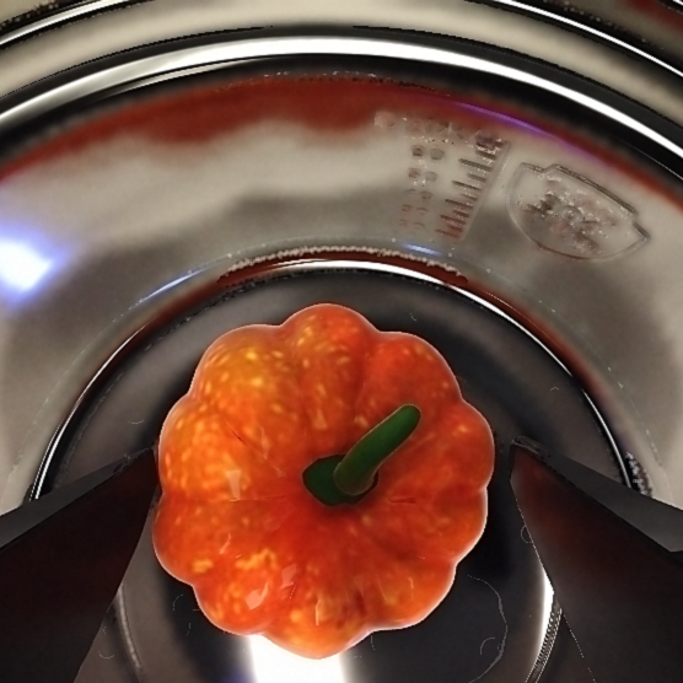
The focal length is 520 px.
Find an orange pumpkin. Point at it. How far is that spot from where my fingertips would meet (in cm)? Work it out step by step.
Where the fingertips would meet: pixel (335, 466), depth: about 13.0 cm
Orange pumpkin: pixel (318, 503), depth: about 10.9 cm
Forward = object depth - fingertip depth = 10.9 - 13.0 = -2.1 cm
Right of the fingertips: about -0.2 cm
Down from the fingertips: about 0.5 cm
Total distance = sqrt(forward^2 + right^2 + down^2) = sqrt((-2.1)^2 + (-0.2)^2 + 0.5^2) = 2.2 cm
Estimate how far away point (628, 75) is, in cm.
8.4
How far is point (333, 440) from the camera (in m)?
0.106
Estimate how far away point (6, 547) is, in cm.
8.0
